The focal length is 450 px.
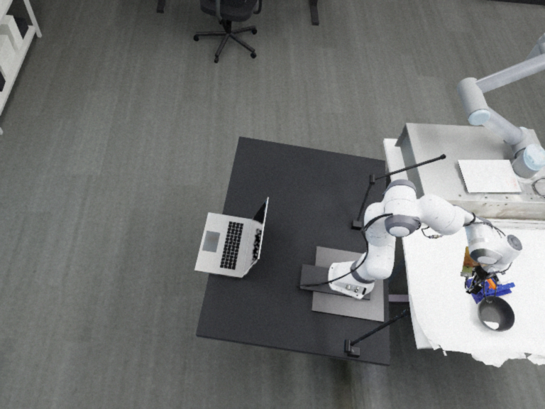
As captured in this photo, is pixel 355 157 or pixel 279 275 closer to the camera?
pixel 279 275

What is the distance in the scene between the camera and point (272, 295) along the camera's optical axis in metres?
2.112

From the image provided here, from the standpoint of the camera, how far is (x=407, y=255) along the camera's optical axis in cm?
232.8

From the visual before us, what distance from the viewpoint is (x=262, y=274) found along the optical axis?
2166 millimetres

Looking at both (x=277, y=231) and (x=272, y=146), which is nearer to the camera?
(x=277, y=231)

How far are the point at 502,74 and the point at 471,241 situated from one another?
994 millimetres

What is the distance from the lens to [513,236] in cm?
168.8

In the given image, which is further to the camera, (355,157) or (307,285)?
(355,157)

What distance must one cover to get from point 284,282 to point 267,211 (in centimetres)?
40.1

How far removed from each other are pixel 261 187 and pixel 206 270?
0.566m

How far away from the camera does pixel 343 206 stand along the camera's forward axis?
2434 millimetres

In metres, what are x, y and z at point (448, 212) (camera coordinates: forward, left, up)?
(1.558, -0.607, -0.028)

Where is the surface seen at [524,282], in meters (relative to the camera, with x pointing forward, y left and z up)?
(2.308, -1.287, -0.398)

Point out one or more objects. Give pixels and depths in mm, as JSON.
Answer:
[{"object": "black bowl", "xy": [494, 309], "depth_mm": 2200}, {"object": "white sign", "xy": [502, 181], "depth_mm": 2377}, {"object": "laptop computer", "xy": [224, 245], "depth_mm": 2213}]

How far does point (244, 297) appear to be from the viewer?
2.091m

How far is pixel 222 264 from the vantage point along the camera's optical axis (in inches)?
84.88

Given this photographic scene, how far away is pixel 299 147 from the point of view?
2632 millimetres

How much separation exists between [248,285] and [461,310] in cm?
104.3
